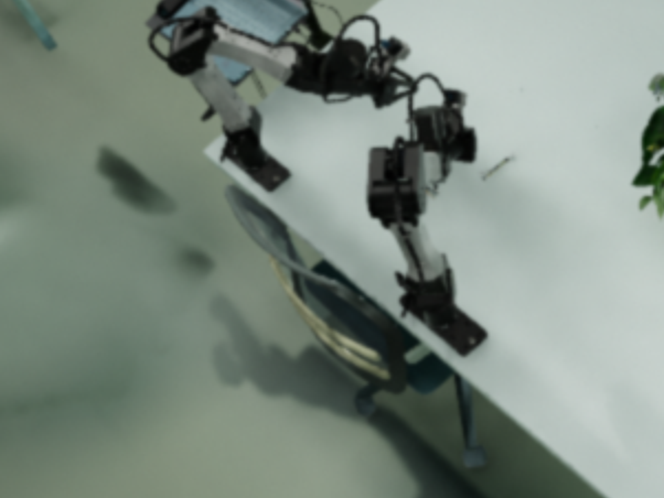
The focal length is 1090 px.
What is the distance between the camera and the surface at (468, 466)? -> 2.75 meters
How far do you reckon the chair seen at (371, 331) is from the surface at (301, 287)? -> 0.33 meters
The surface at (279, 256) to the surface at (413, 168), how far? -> 0.43 meters
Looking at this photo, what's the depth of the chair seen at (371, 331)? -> 2.38 meters
